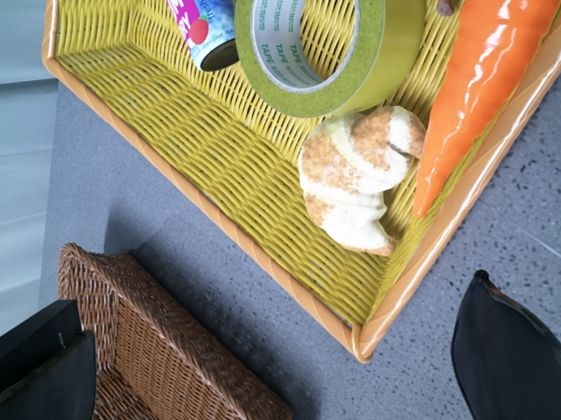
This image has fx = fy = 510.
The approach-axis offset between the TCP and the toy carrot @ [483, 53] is 0.136 metres.
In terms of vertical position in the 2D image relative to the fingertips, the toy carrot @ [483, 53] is further up.
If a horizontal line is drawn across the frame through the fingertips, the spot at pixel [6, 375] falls below it.
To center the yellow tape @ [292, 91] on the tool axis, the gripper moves 0.008 metres to the right and 0.027 metres up.
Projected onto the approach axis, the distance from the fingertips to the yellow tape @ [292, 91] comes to 0.207 metres.
